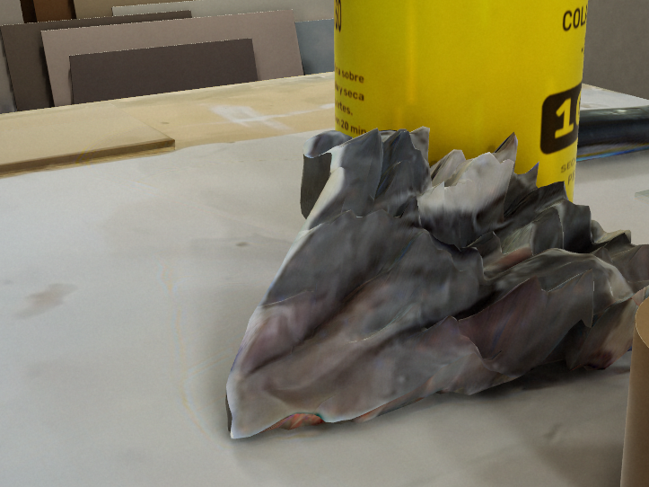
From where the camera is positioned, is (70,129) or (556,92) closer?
(556,92)

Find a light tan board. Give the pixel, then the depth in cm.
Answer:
(95, 123), 61.9 cm

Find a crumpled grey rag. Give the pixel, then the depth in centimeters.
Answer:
(363,336), 30.7 centimeters

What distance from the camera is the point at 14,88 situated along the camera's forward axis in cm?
126.8

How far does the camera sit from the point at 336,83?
1.346 ft

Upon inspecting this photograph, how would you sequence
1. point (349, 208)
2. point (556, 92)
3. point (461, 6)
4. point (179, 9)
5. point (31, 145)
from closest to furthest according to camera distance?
point (349, 208), point (461, 6), point (556, 92), point (31, 145), point (179, 9)

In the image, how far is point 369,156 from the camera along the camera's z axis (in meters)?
0.327

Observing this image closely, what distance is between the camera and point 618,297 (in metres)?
0.312

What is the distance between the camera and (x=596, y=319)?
11.74 inches

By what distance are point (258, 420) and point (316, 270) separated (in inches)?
2.11

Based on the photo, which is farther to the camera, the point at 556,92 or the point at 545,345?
the point at 556,92

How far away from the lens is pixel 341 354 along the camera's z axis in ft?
0.974

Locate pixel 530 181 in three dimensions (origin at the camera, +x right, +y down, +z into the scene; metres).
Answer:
(0.076, -0.023, 0.368)

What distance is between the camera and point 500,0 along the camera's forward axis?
0.360 meters

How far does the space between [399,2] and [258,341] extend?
0.471 feet

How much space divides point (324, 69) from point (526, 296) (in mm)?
1184

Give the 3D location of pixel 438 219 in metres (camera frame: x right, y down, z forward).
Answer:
(0.038, -0.008, 0.332)

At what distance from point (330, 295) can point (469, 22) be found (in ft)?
0.392

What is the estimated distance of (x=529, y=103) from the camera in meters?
0.378
